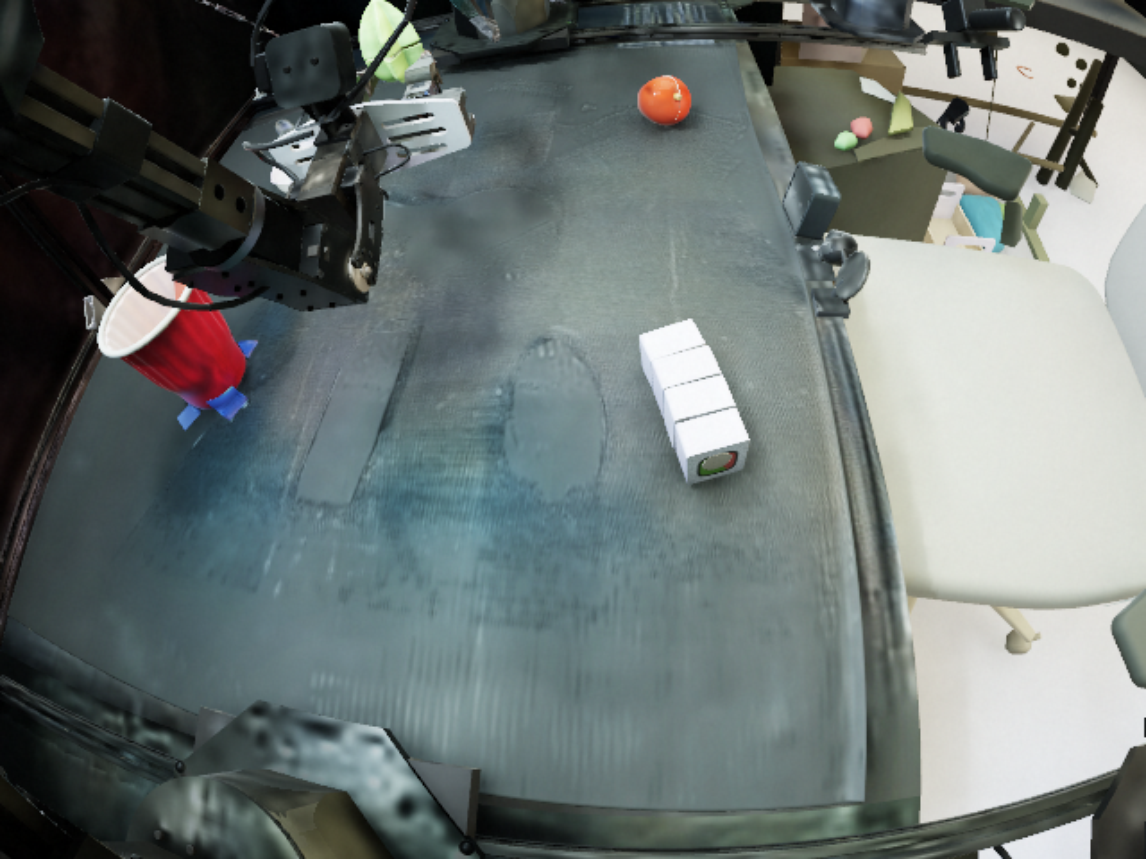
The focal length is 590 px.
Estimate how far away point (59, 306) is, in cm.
46.8
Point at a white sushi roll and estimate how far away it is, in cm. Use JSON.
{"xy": [688, 398], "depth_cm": 33.4}
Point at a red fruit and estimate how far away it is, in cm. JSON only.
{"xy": [659, 111], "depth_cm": 51.2}
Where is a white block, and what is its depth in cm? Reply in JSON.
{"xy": [690, 337], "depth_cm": 35.6}
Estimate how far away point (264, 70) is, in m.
0.278
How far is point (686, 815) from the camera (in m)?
0.255
